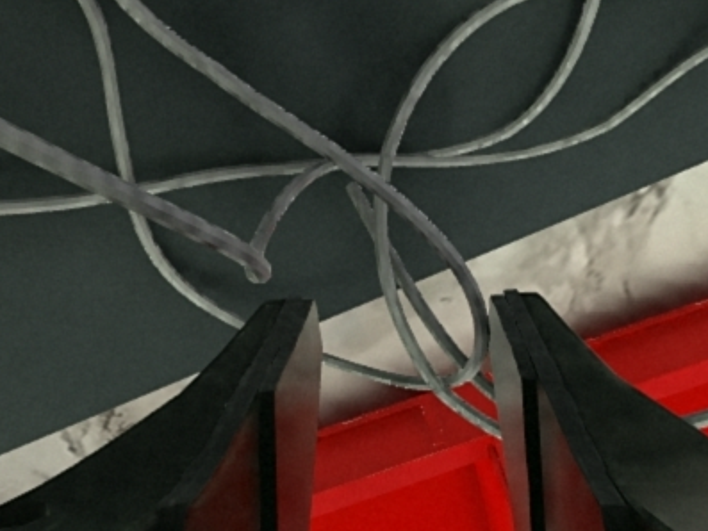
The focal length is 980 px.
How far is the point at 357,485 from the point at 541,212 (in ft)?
0.376

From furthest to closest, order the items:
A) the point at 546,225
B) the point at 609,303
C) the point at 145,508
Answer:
the point at 609,303, the point at 546,225, the point at 145,508

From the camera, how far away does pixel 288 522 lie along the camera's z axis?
0.117 m

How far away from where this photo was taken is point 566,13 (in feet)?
0.523

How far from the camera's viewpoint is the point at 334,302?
19.7cm

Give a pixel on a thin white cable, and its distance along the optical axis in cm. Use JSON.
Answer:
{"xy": [441, 385], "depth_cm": 16.1}

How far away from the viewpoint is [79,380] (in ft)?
0.641

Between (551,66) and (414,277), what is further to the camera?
(414,277)

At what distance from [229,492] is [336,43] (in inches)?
3.29

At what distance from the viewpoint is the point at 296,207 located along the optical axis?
176mm

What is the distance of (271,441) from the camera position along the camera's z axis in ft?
0.353

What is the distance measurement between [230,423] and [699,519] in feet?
0.163

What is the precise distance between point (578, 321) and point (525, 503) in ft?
0.619

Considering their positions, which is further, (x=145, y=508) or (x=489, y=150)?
(x=489, y=150)

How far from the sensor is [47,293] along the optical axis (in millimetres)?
177

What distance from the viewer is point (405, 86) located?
0.163m

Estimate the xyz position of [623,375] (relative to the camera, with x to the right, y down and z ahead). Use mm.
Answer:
(77, 32, 276)

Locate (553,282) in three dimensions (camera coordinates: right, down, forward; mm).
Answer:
(58, 5, 280)
